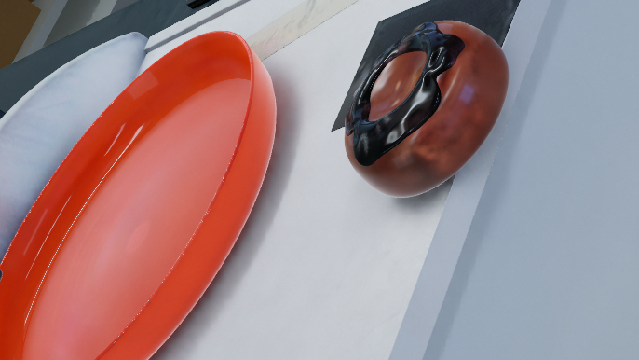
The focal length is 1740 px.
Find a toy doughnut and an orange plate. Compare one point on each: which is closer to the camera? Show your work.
Toy doughnut: pixel (425, 145), depth ≈ 53.9 cm
Orange plate: pixel (71, 315), depth ≈ 73.1 cm
Compare the depths: 53.9 < 73.1
Closer: toy doughnut
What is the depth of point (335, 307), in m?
0.56
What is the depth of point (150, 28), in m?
1.24
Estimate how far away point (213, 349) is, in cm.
61.7
